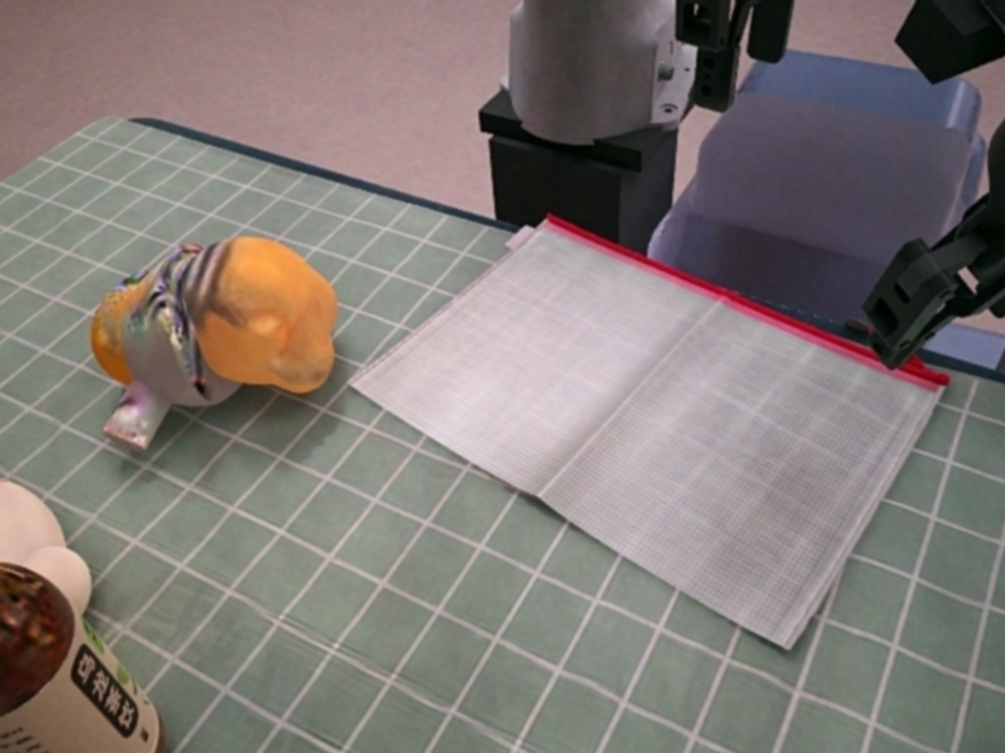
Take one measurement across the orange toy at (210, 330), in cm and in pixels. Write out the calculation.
Physical size: about 15.8 cm
Edge pixels: (104, 369), (332, 287)
Size in the image = sqrt((332 - 104)^2 + (369 - 287)^2) = 242 px
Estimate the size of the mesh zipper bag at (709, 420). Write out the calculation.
Physical size: about 33.9 cm
Edge pixels: (474, 281), (872, 517)
Size in the image = sqrt((872 - 474)^2 + (517 - 281)^2) = 463 px
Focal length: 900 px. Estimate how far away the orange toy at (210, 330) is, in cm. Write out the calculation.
Distance from the camera = focal length * physical size / size in the image = 900 * 15.8 / 242 = 58.8 cm
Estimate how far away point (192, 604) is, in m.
0.531
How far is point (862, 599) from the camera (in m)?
0.511
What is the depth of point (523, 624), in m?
0.511
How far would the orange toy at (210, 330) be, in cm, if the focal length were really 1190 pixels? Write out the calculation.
Distance from the camera = focal length * physical size / size in the image = 1190 * 15.8 / 242 = 77.7 cm
